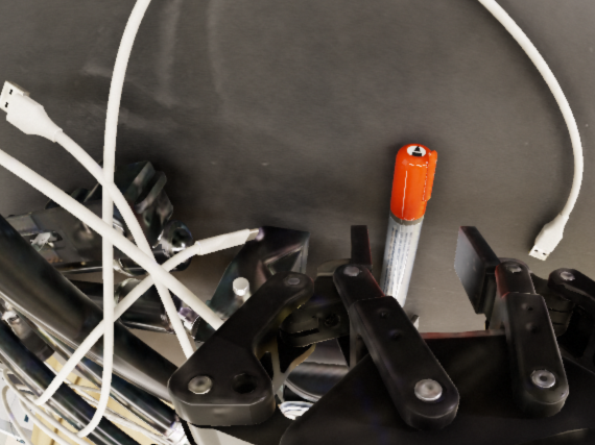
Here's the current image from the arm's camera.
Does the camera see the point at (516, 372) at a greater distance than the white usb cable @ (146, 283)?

no

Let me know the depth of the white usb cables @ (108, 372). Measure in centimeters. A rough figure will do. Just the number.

17

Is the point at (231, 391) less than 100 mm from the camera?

yes

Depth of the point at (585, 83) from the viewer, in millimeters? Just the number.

135

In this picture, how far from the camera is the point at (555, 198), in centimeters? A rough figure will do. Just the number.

19

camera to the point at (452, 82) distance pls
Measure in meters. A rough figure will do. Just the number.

0.15

